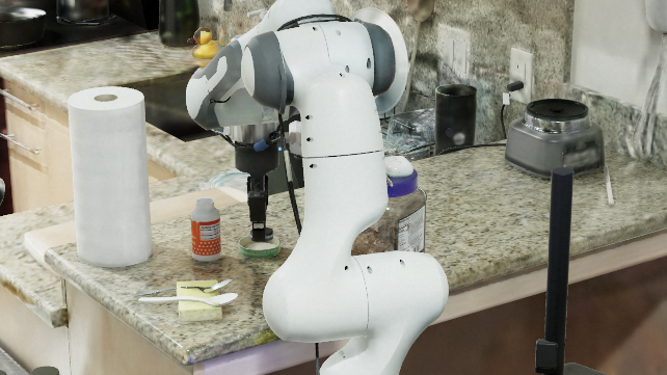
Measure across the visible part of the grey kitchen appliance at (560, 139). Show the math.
Real size ≈ 18.7 cm
Opposite edges: (507, 139), (603, 139)
Apparent size = 603 − 507 = 96 px
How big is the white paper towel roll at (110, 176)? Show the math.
Real size ≈ 30.6 cm
Opposite edges: (105, 87), (116, 266)
Apparent size = √((116 − 105)² + (266 − 87)²) = 179 px
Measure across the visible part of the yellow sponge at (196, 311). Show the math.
Real size ≈ 6.9 cm
Opposite edges: (178, 311), (222, 311)
Apparent size = 222 − 178 = 44 px
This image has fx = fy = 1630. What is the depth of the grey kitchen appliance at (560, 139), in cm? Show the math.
Depth = focal length × real size ÷ apparent size = 1630 × 18.7 ÷ 96 = 317.5 cm
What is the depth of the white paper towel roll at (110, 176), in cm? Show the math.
Depth = focal length × real size ÷ apparent size = 1630 × 30.6 ÷ 179 = 278.6 cm
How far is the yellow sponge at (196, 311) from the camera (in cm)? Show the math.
Depth = focal length × real size ÷ apparent size = 1630 × 6.9 ÷ 44 = 255.6 cm
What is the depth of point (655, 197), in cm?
305.7
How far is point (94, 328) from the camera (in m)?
2.828
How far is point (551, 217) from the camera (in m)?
1.912
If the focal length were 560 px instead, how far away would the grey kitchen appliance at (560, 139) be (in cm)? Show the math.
Depth = focal length × real size ÷ apparent size = 560 × 18.7 ÷ 96 = 109.1 cm
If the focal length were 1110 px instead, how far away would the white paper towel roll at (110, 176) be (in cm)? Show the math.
Depth = focal length × real size ÷ apparent size = 1110 × 30.6 ÷ 179 = 189.8 cm
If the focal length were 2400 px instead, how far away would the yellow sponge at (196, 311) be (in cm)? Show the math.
Depth = focal length × real size ÷ apparent size = 2400 × 6.9 ÷ 44 = 376.4 cm
